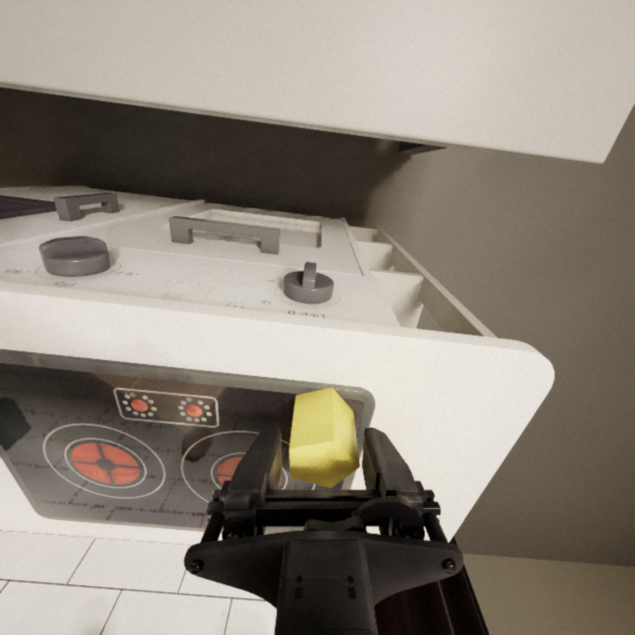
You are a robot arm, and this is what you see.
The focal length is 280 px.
Query: distance from camera to the yellow block at 324,420? (in meters) Just the number.
Result: 0.154
Query: What's the straight distance from the oven door at 321,245 over to the oven knob at 80,251? (in meters) Just the number.
Result: 0.253
Query: From this vantage point, how far off is the oven door at 321,245? (in meters) Just the number.
Result: 0.375
